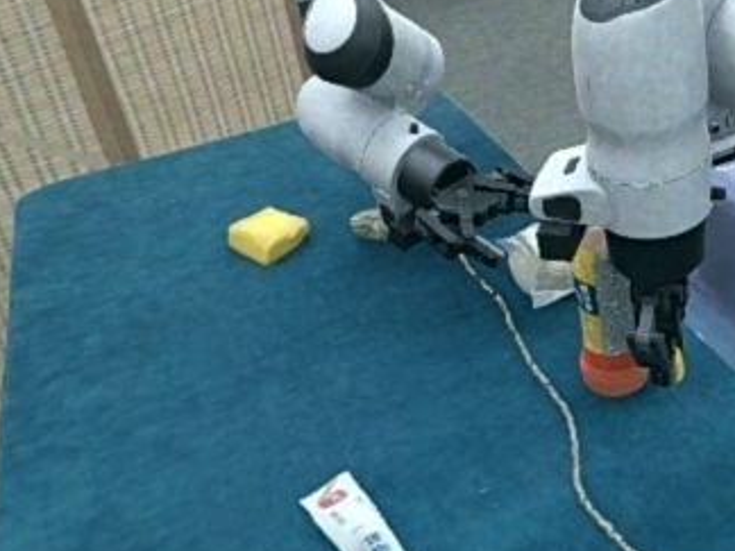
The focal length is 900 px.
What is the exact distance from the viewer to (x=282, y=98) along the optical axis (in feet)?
6.901

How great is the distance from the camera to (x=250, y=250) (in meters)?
1.225

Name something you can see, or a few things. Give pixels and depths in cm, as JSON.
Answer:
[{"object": "yellow block", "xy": [273, 241], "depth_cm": 119.7}]

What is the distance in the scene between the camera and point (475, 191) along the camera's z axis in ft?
3.083

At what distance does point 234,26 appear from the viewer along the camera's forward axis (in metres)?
1.960

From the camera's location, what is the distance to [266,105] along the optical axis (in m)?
2.079

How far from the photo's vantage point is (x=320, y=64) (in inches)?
36.44

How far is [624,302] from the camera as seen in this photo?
81.4cm
